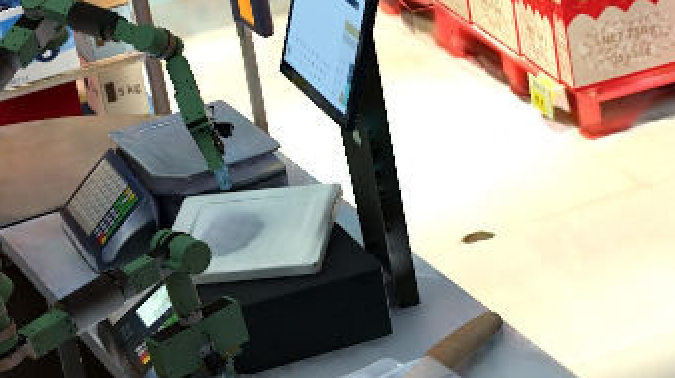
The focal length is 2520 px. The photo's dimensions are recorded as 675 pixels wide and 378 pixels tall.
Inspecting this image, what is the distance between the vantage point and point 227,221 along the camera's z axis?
4486 mm

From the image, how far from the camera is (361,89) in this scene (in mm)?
4111

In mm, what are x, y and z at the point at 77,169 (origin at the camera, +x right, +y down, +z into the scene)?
(-545, -42, 5271)

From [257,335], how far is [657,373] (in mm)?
1713

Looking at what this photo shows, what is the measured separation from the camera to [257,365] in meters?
4.236

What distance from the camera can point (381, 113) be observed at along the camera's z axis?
167.35 inches

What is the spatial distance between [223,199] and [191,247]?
793mm

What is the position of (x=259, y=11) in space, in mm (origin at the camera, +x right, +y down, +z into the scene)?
(-146, -333, 4724)

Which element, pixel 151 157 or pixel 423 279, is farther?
pixel 151 157

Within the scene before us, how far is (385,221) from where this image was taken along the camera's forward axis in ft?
14.169

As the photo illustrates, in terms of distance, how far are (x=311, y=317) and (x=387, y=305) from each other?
136mm

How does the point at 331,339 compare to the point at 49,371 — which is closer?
the point at 331,339

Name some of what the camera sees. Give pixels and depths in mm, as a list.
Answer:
- black electronic machine (357,315): 4262 mm
- pale weighing pan (295,241): 4347 mm

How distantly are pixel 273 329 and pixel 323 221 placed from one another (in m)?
0.272

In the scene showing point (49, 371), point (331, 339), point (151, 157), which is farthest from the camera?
point (49, 371)

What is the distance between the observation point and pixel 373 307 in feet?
13.995

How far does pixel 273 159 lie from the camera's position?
15.675 feet

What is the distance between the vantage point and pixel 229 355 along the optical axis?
3.956 metres
